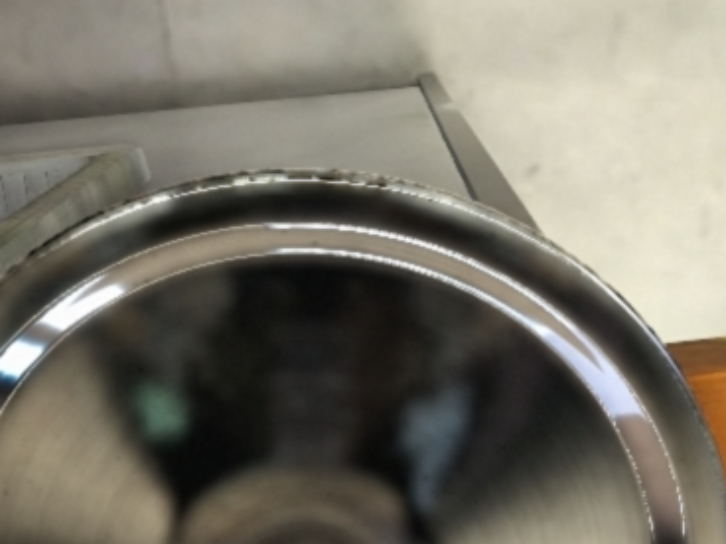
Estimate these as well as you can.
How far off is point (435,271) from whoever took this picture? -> Roughly 11.9 cm
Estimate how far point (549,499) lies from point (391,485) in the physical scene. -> Roughly 1.8 cm
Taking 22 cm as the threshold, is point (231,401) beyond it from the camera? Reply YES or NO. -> NO
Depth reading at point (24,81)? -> Roughly 68.2 cm
